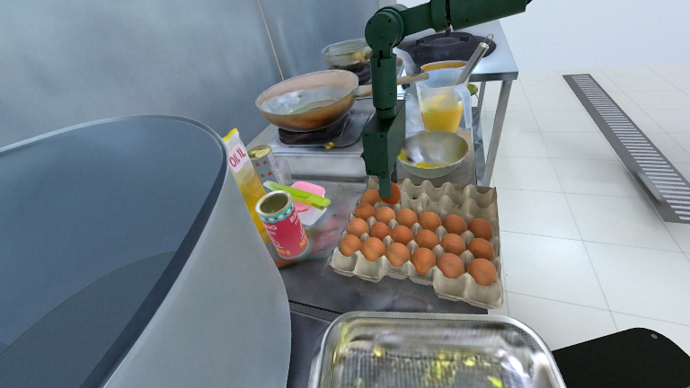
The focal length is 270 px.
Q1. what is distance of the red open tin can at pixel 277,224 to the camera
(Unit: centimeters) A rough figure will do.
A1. About 52 cm

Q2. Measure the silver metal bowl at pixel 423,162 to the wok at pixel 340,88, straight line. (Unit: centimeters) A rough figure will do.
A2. About 36 cm

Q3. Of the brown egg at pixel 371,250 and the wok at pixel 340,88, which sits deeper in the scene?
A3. The wok

